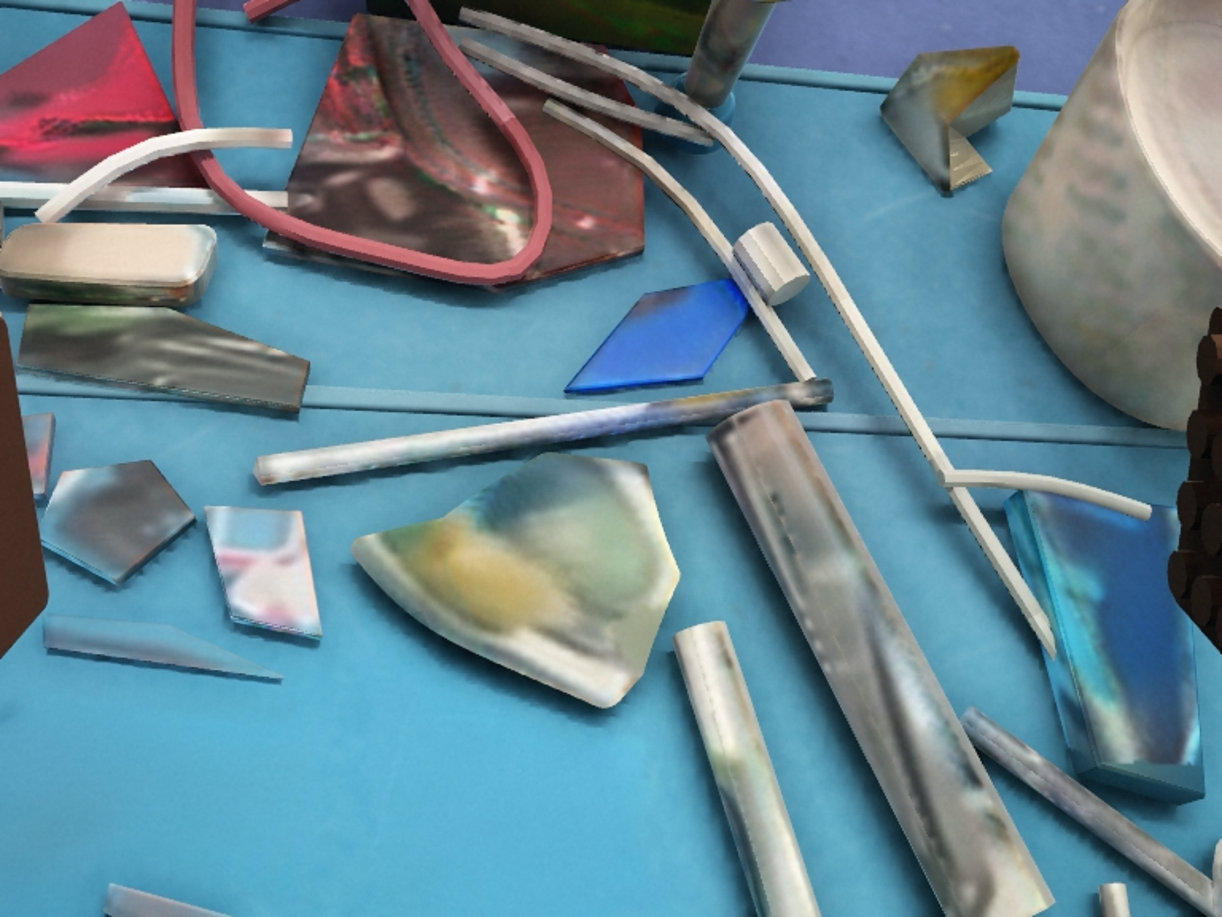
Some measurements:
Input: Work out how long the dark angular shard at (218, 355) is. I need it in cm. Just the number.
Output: 5.2
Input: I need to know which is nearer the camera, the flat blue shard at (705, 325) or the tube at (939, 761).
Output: tube
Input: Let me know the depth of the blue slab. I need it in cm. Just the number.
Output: 27.7
